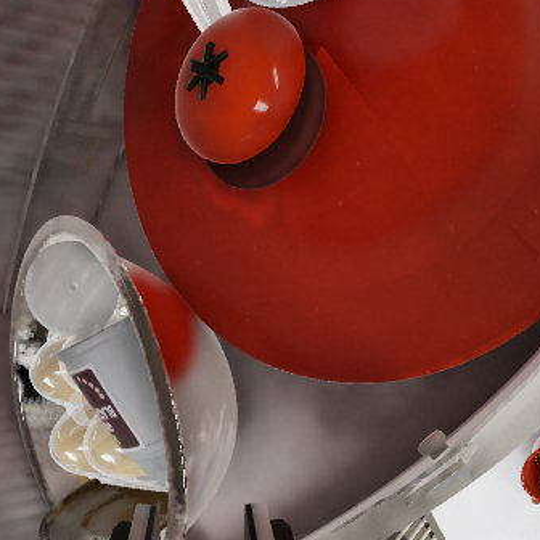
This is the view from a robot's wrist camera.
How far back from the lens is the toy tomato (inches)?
5.9 inches
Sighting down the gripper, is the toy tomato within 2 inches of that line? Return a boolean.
False
